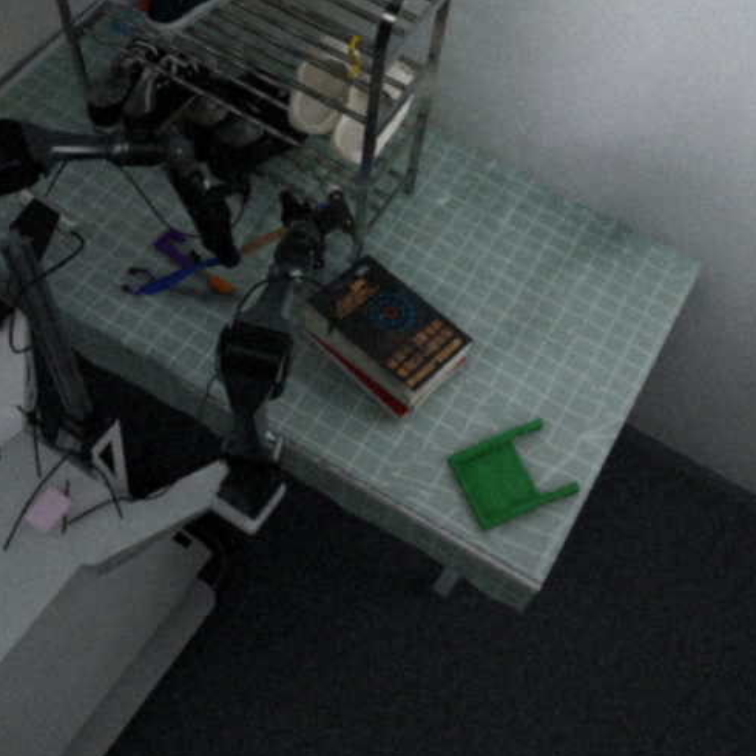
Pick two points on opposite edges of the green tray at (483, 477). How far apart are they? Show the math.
Physical span ≈ 14.6 cm
Opposite edges: (496, 435), (529, 510)
Apparent span = √((529 - 496)² + (510 - 435)²) = 82 px
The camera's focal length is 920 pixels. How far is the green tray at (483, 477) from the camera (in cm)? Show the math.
Distance from the camera = focal length · physical span / apparent span = 920 · 14.6 / 82 = 163.8 cm
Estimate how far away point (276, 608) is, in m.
2.246
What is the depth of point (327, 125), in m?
1.660
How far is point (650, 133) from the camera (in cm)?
171.7
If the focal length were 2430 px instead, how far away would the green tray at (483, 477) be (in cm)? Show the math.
Distance from the camera = focal length · physical span / apparent span = 2430 · 14.6 / 82 = 432.7 cm
